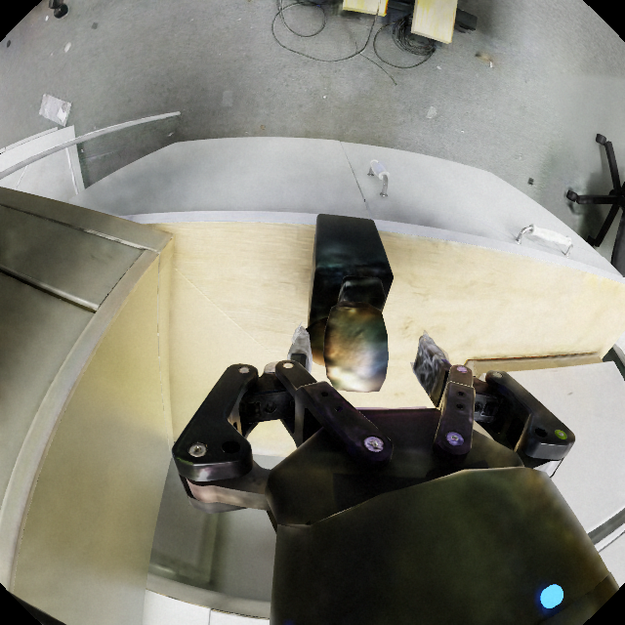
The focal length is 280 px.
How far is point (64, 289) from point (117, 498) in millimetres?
248

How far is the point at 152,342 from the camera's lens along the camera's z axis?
0.30m

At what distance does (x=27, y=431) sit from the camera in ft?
0.32

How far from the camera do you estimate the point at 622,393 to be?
28.5cm

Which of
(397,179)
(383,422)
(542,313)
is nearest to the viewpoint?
(383,422)

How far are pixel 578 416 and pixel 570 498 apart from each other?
0.14 metres

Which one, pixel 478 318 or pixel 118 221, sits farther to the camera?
pixel 478 318

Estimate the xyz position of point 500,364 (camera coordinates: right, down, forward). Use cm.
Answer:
(30.3, 8.4, 38.5)

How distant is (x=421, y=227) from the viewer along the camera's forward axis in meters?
0.28

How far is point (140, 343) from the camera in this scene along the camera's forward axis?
0.25m

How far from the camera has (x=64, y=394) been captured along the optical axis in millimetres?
122

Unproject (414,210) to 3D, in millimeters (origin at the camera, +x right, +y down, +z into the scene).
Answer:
(148, -148, 377)

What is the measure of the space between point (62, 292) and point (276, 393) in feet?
0.64

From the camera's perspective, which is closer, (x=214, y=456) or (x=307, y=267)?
(x=214, y=456)

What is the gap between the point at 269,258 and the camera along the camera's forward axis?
0.29 meters

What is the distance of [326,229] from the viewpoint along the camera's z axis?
0.23m

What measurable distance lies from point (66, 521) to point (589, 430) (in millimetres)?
607
